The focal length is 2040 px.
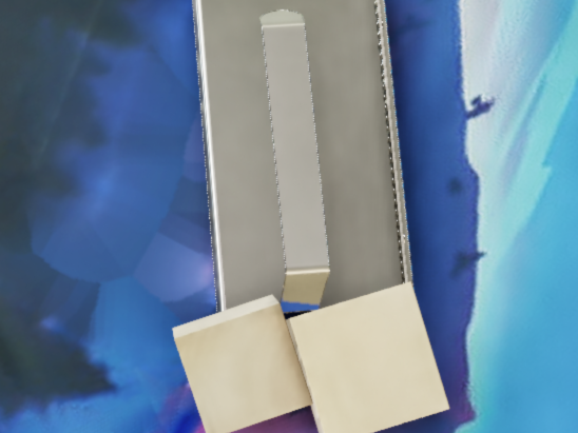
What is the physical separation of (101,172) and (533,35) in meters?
0.227

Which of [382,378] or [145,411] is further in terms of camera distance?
[145,411]

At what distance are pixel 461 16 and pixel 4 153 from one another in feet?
0.784

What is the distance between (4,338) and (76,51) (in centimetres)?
15.0

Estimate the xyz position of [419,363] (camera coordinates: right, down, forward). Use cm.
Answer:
(5.9, 6.7, 92.3)

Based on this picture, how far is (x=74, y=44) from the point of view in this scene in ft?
3.373

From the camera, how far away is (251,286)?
3.247ft

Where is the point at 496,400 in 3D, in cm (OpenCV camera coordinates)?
(10.0, 8.9, 98.0)

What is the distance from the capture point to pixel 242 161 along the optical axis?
39.56 inches

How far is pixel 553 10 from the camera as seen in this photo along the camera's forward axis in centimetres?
102.7

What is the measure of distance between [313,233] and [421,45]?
15.2 cm

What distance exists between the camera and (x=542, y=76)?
1.019 meters

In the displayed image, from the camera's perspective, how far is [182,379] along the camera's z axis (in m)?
0.986

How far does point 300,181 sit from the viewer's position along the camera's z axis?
92.3cm

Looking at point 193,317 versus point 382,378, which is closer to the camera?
point 382,378

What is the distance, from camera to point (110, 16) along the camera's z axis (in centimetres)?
103.1

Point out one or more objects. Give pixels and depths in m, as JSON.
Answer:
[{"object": "metal bracket", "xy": [294, 232], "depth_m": 0.918}, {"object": "light tan cube", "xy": [248, 353], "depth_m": 0.931}]

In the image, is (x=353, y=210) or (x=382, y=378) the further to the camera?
(x=353, y=210)
